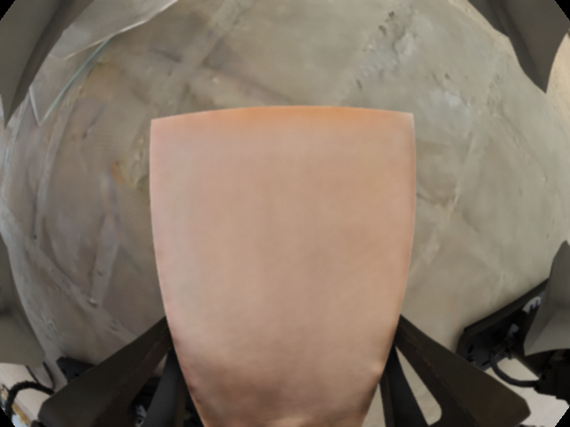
What is the distance between the camera and the orange brick at pixel (318, 314), in m? A rough figure will do. Tell me briefly.
Estimated at 0.07 m.

If I drew a straight line from the surface at (215, 310) to the surface at (96, 390), how long would it be, in m? A rough figure will do. Tell me briefly.
About 0.05 m.

How far from the camera would you say the surface at (142, 102) is, in m? A rough figure will do. Tell me briefly.
Roughly 0.13 m from the viewpoint.

Could you estimate how far the surface at (475, 81) is from the camera, in m? A rough figure will do. Tell me briefly.
I'd estimate 0.13 m.

So how far is the surface at (138, 4) from the orange brick at pixel (318, 314), in m? A rough figure will do. Tell me briefly.
About 0.15 m.

Could you tell me how far apart the surface at (271, 240) and the surface at (475, 81) really are, in m? A rough figure will do. Tell me briefly.
Estimated: 0.21 m.

